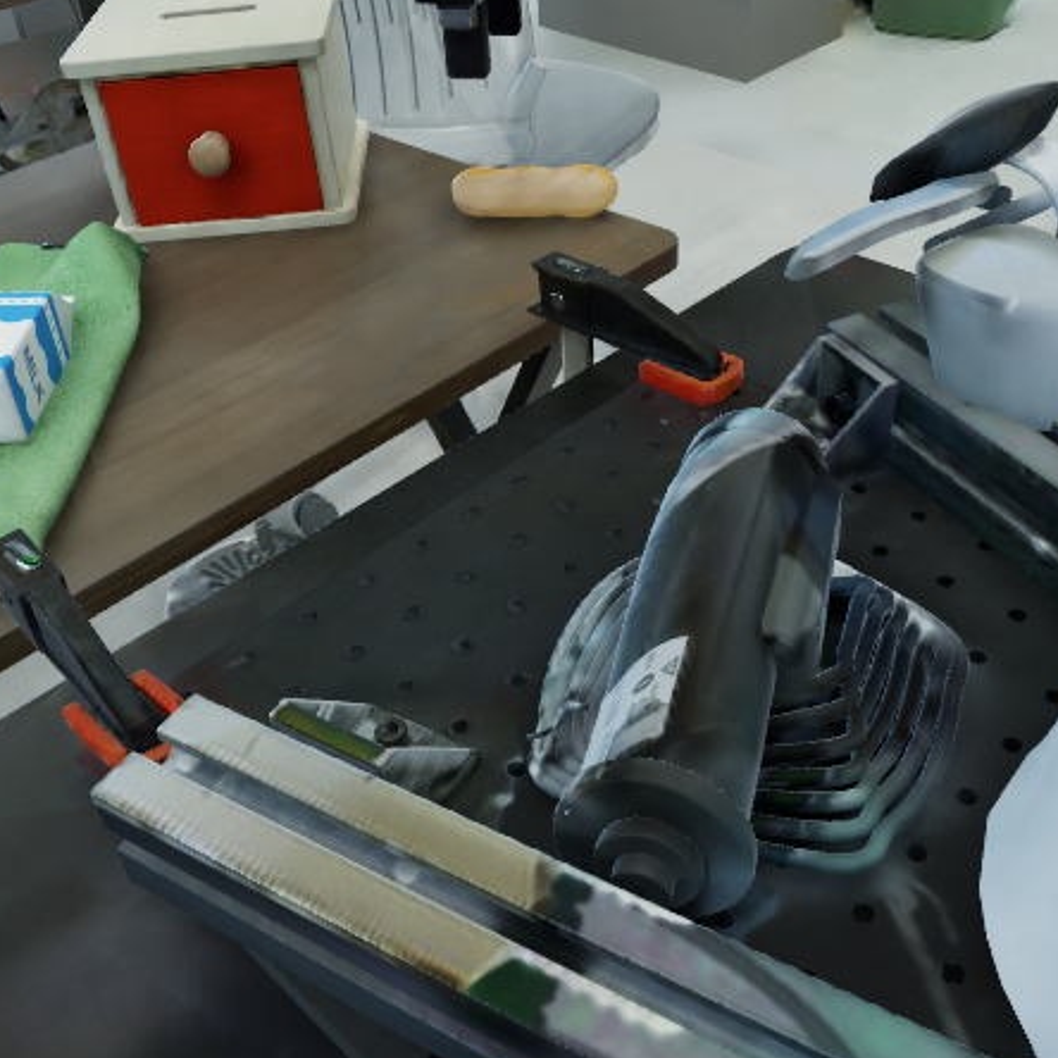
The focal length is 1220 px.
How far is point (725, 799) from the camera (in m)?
0.282
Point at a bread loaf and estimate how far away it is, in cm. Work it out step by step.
Location: (508, 198)
Endpoints: (453, 190), (619, 190)
Apparent size = 619 - 453 = 166 px
Physical size ≈ 9.8 cm
Depth = focal length · physical size / apparent size = 1220 · 9.8 / 166 = 72.0 cm
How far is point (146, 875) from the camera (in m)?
0.326
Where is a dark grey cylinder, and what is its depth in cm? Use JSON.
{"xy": [766, 537], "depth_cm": 35.8}
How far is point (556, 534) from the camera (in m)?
0.440
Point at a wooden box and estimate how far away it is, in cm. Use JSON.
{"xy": [234, 58], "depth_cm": 67.1}
